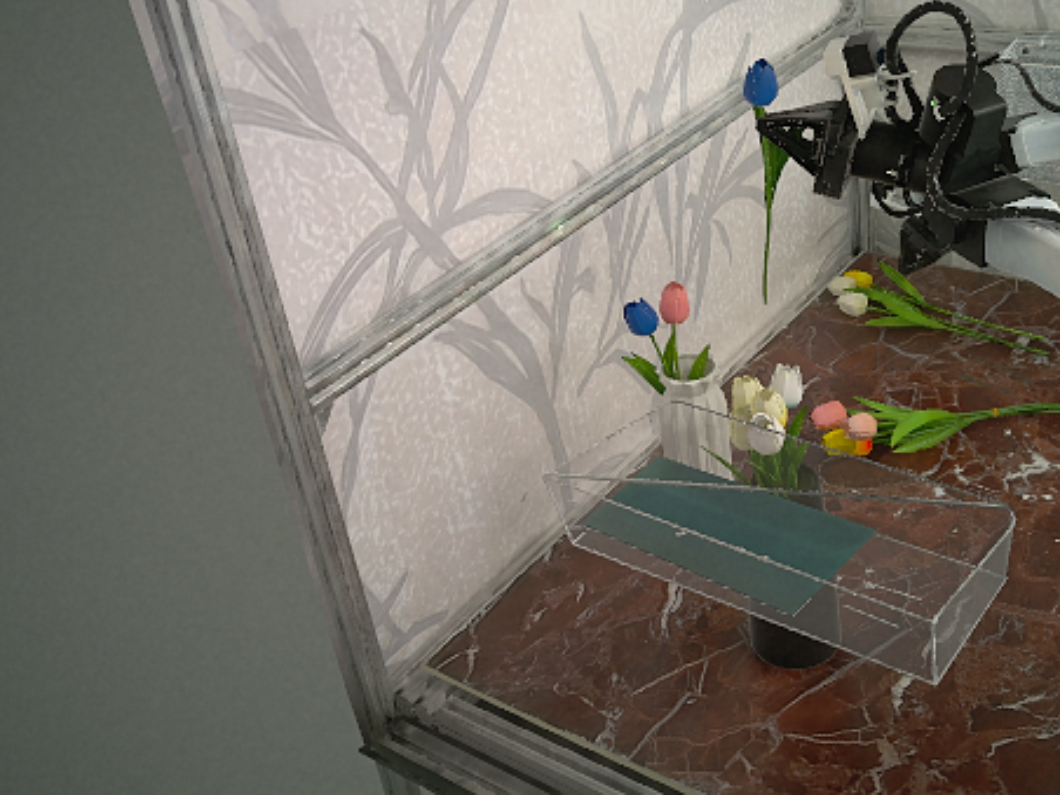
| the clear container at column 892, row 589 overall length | 0.34m |
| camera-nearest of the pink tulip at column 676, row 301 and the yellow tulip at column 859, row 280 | the pink tulip |
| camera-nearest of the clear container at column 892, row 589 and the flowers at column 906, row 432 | the clear container |
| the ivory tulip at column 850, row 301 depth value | 2.00m |
